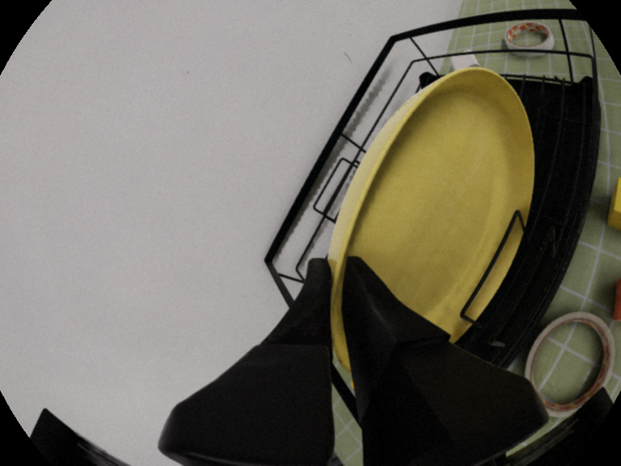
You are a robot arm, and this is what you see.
Seen from the camera, which is farther off, the spot at (484, 269) or the spot at (259, 181)? Tell me briefly. -> I think the spot at (259, 181).
How far away does the spot at (550, 330) sit from the point where this was shot? Tell me briefly. -> Estimated at 0.12 meters.
Compute the depth of the black dish rack near (297, 206) in camera coordinates. Tell me briefly. -> Its depth is about 0.32 meters.
Work out how far the spot at (345, 56) is from the camera's viewpoint. Tell me briefly. -> Depth: 0.30 meters.
